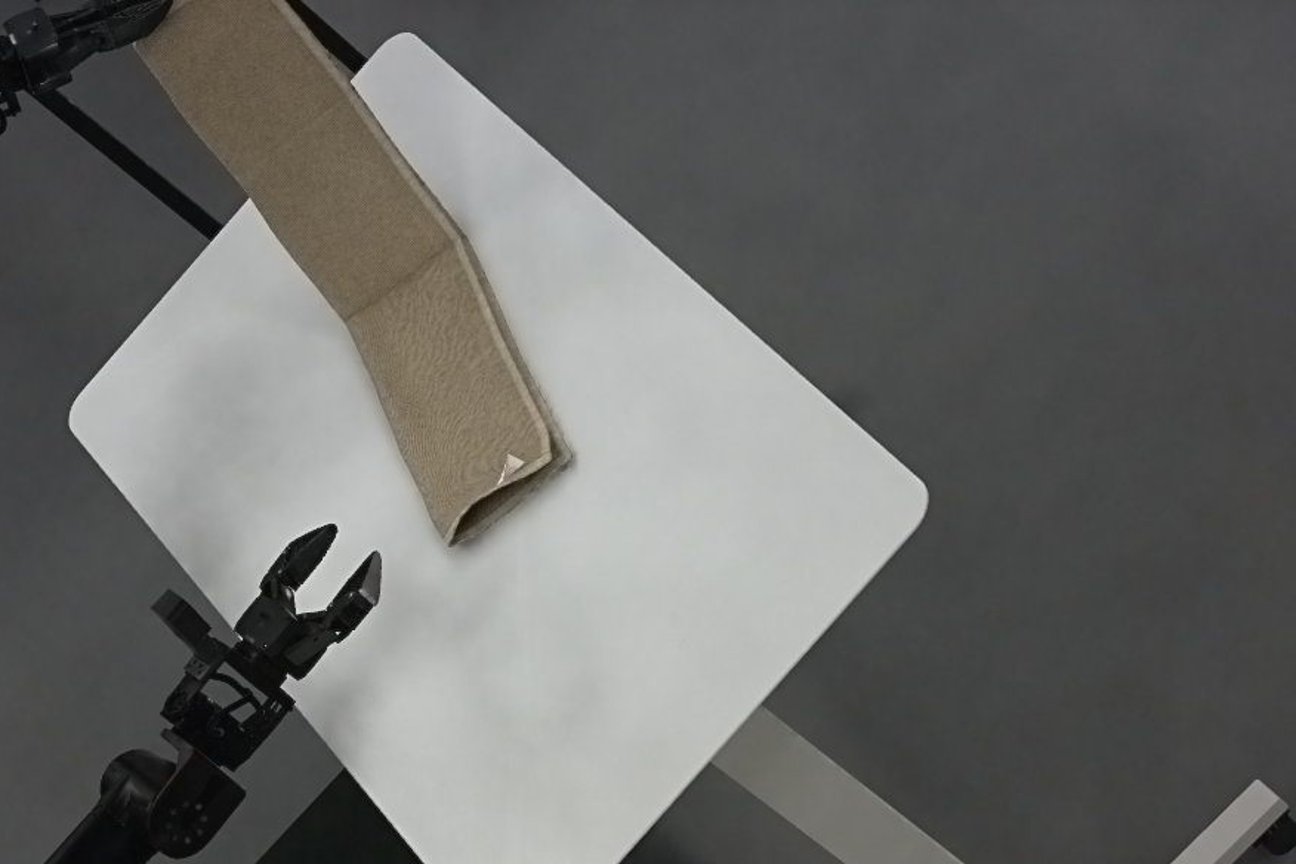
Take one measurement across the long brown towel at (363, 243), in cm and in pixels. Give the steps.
Physical size ≈ 16.3 cm
Edges: (309, 278), (436, 198)
Apparent size = √((436 - 309)² + (278 - 198)²) = 150 px
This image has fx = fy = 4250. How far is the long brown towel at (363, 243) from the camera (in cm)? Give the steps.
Distance = focal length · physical size / apparent size = 4250 · 16.3 / 150 = 461.8 cm
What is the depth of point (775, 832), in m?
4.988
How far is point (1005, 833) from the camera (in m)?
4.767
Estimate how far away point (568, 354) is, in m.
4.378
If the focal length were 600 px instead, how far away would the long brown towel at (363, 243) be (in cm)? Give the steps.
Distance = focal length · physical size / apparent size = 600 · 16.3 / 150 = 65.2 cm
